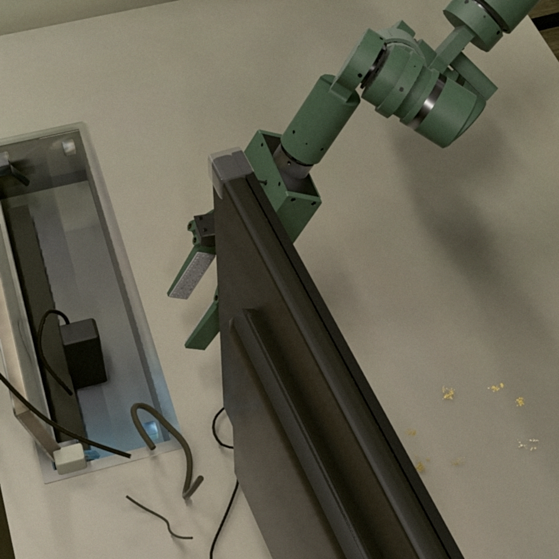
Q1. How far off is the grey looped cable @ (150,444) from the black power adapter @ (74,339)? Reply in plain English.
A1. 20cm

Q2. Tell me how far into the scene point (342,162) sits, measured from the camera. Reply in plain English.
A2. It's 159cm away.

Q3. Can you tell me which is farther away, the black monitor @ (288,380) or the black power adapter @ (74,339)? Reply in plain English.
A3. The black power adapter, I'd say.

